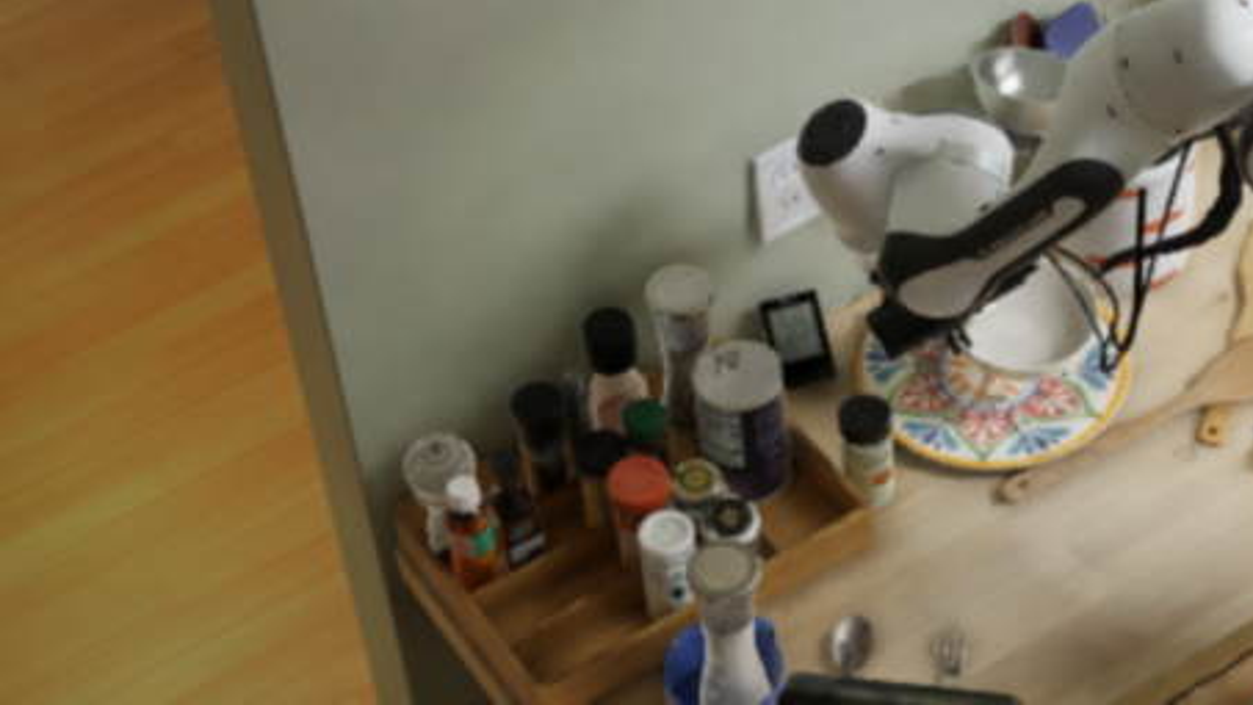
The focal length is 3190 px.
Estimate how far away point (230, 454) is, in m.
4.293
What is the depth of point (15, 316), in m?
4.494
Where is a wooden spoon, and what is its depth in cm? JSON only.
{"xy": [1246, 358], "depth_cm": 306.6}
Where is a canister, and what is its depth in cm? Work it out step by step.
Location: (737, 371)
Edge pixels: (697, 426), (787, 416)
Size in the image = sqrt((787 - 697)**2 + (426 - 416)**2) = 91 px
True size ~ 8.4 cm
Distance from the camera = focal length * true size / size in the image = 3190 * 8.4 / 91 = 294.5 cm
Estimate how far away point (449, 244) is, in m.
2.795
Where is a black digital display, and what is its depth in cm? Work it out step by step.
Location: (806, 324)
Edge pixels: (785, 296), (807, 383)
Size in the image = sqrt((807 - 785)**2 + (383 - 296)**2) = 90 px
True size ~ 8.7 cm
Distance from the camera = focal length * true size / size in the image = 3190 * 8.7 / 90 = 308.4 cm
